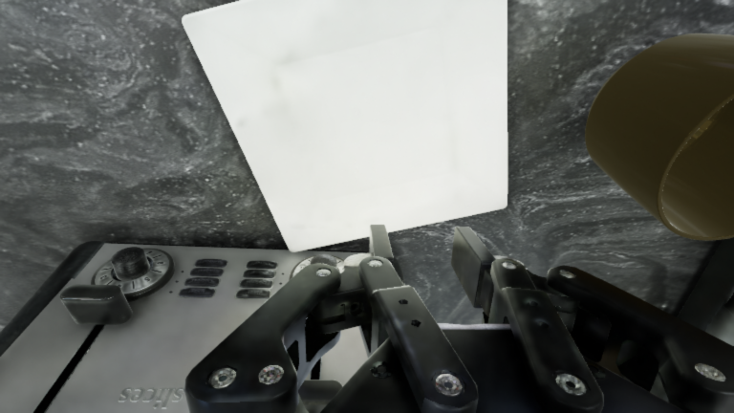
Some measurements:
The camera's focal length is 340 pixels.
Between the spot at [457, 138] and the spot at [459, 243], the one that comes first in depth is the spot at [459, 243].
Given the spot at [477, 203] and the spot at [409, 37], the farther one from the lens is the spot at [477, 203].
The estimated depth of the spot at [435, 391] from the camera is 6.7 cm.
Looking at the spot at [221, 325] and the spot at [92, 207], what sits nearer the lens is the spot at [221, 325].
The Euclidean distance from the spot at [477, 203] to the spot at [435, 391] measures 22.6 cm.
